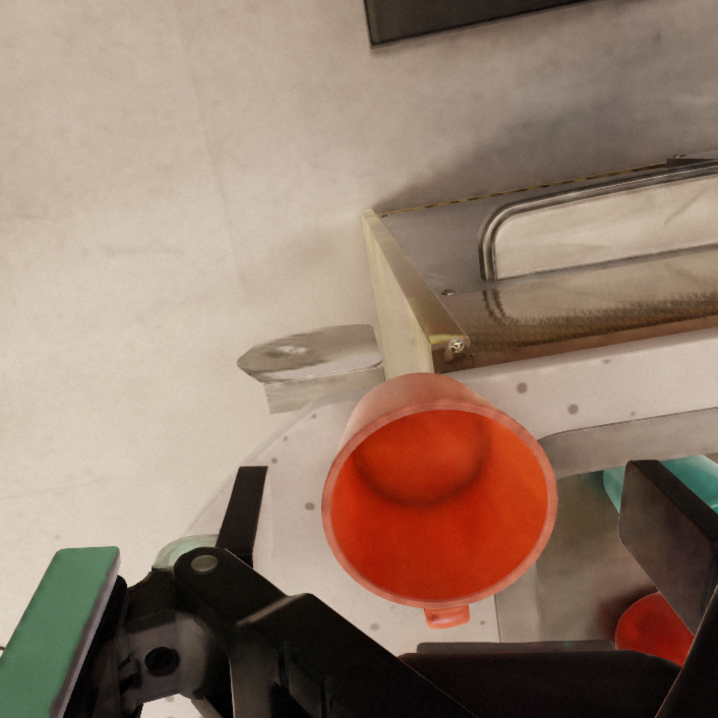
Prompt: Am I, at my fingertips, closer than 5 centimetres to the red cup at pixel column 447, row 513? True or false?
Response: True

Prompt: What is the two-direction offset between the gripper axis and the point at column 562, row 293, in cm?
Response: To line the gripper up with the point at column 562, row 293 in its own frame, it should move 6.4 centimetres to the right and 2.4 centimetres up.

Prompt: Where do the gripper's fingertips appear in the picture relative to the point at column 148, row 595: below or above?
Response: In the picture, the gripper's fingertips are above the point at column 148, row 595.

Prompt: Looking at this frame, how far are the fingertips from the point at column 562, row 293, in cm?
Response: The point at column 562, row 293 is 12.3 centimetres away.

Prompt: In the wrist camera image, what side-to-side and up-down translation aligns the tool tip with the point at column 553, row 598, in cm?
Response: Correction is 7.4 centimetres to the right and 11.5 centimetres down.

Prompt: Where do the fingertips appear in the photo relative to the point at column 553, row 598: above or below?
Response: In the photo, the fingertips are above the point at column 553, row 598.

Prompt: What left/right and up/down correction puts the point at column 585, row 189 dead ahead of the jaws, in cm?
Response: Shift 9.2 centimetres to the right and 5.9 centimetres up.

